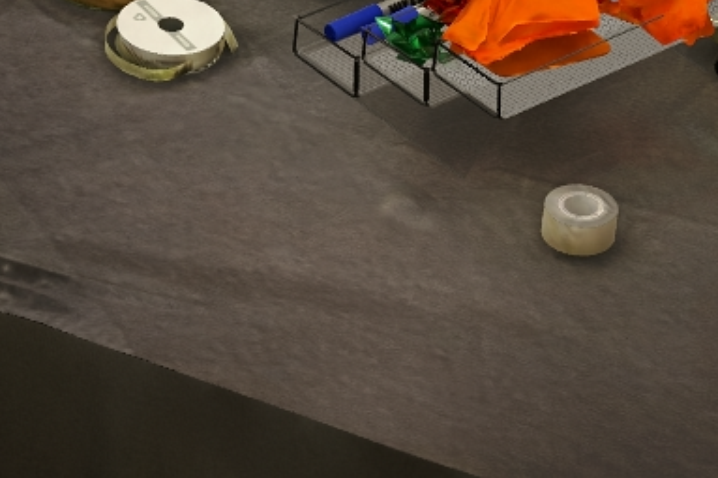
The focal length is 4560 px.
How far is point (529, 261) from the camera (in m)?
3.29
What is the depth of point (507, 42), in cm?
331.6
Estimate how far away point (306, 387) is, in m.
3.14
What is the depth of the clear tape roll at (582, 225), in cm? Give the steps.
Actual span ≈ 5.3 cm
Opposite edges: (543, 215), (616, 223)
Span in pixels = √((616 - 543)² + (223 - 215)²) = 73 px
Depth = focal length · actual span / span in pixels = 4560 · 5.3 / 73 = 331.1 cm
